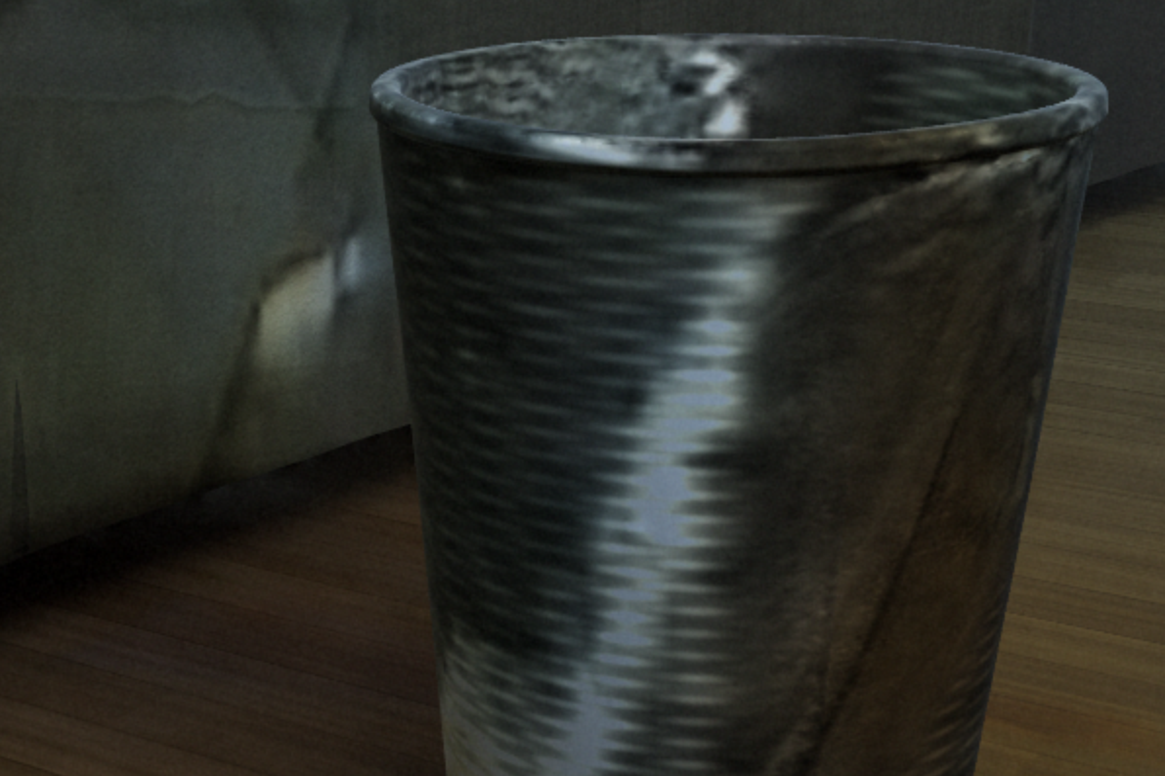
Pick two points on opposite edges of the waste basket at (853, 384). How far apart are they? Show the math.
Actual size ≈ 23.2 cm
Edge pixels: (418, 498), (1027, 498)
Size in the image = 1027 - 418 = 609 px
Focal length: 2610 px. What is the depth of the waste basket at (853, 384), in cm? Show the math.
Depth = focal length * actual size / size in the image = 2610 * 23.2 / 609 = 99.4 cm
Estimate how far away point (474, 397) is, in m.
0.976
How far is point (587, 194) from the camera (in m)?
0.906
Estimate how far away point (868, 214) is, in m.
0.894
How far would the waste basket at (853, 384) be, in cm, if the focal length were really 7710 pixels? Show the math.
Depth = focal length * actual size / size in the image = 7710 * 23.2 / 609 = 293.7 cm
